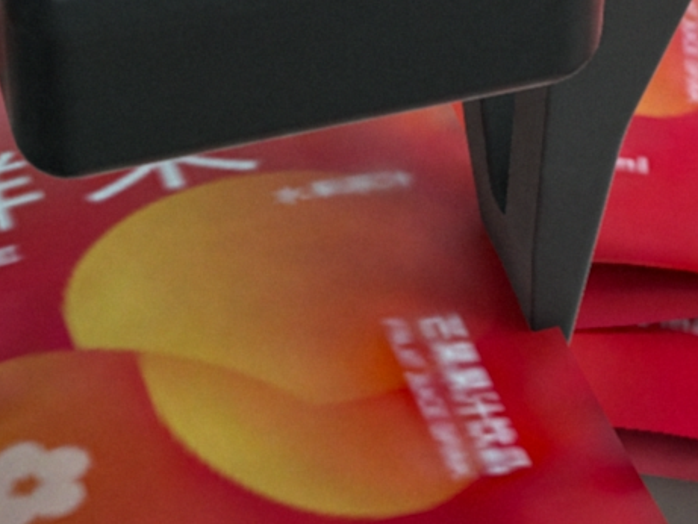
Q1. Please compare the spot at pixel [173, 346] and the spot at pixel [179, 84] and say which is nearer to the camera.
A1. the spot at pixel [179, 84]

Q2. I wonder if the spot at pixel [639, 282] is further away from the camera than the spot at pixel [604, 55]. Yes or no?
A2. yes

Q3. What depth would a depth sensor at the camera report for the spot at pixel [668, 68]? I need it in inches.
A3. approximately 25.5 in

Q4. The spot at pixel [191, 180]: more than 30 in from the lens or not? Yes or no?
A4. no

Q5. How far does the camera sit from the spot at pixel [336, 182]? I need it in inches.
A5. approximately 20.1 in

